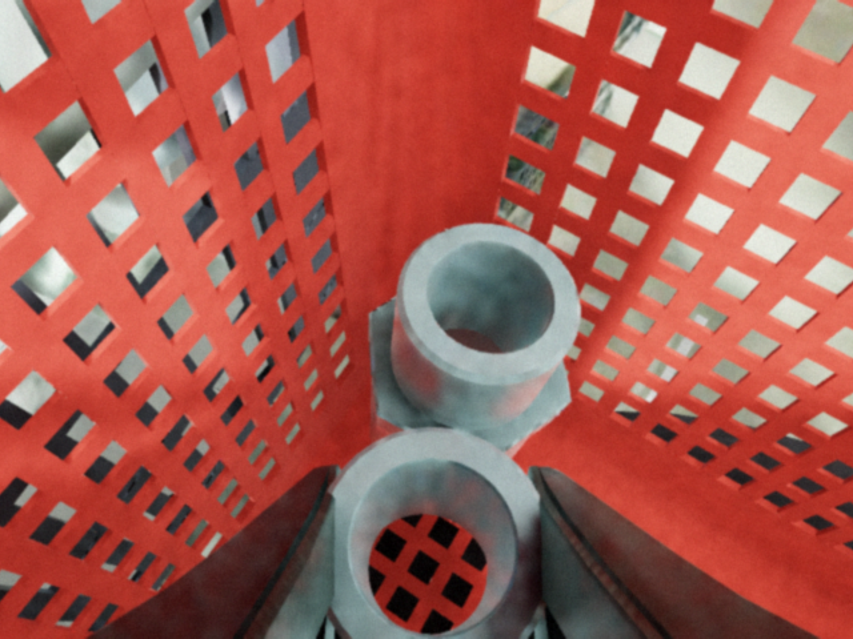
Along the approach direction, how far must the gripper still advance to reach the red mesh basket @ (x=435, y=121)? [m] Answer: roughly 0.032 m
Determine the lateral and vertical displacement of the end effector required to align it with the red mesh basket @ (x=435, y=121) in the gripper frame. [m] Answer: 0.001 m to the right, 0.045 m up
